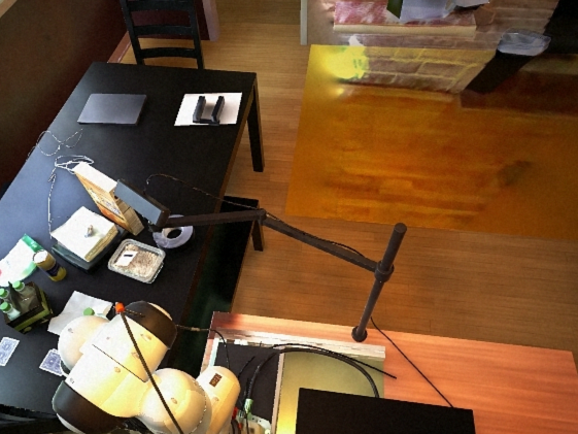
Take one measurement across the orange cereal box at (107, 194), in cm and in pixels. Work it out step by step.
Real span ≈ 33.0 cm
Edge pixels: (85, 162), (135, 234)
Span in the image = sqrt((135 - 85)^2 + (234 - 162)^2) = 88 px
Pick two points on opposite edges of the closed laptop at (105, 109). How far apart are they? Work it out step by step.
Real span ≈ 30.6 cm
Edge pixels: (83, 109), (142, 109)
Span in the image = 142 - 83 = 59 px
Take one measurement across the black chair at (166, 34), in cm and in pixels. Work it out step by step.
Real span ≈ 40.9 cm
Edge pixels: (128, 34), (199, 34)
Span in the image = 199 - 128 = 71 px
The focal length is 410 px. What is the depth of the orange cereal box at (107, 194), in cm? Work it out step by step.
Distance from the camera = focal length * real span / span in the image = 410 * 33.0 / 88 = 153.8 cm
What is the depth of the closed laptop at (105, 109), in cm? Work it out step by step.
Distance from the camera = focal length * real span / span in the image = 410 * 30.6 / 59 = 212.6 cm
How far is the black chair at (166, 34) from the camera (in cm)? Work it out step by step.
Distance from the camera = focal length * real span / span in the image = 410 * 40.9 / 71 = 236.2 cm
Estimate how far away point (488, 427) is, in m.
1.230
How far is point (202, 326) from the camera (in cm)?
173.4
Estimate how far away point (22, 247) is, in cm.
161.1
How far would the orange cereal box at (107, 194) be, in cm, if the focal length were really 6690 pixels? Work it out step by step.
Distance from the camera = focal length * real span / span in the image = 6690 * 33.0 / 88 = 2508.8 cm
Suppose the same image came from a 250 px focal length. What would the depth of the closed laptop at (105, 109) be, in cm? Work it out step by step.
Distance from the camera = focal length * real span / span in the image = 250 * 30.6 / 59 = 129.7 cm
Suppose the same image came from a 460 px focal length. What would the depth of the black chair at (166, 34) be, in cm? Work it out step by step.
Distance from the camera = focal length * real span / span in the image = 460 * 40.9 / 71 = 265.0 cm
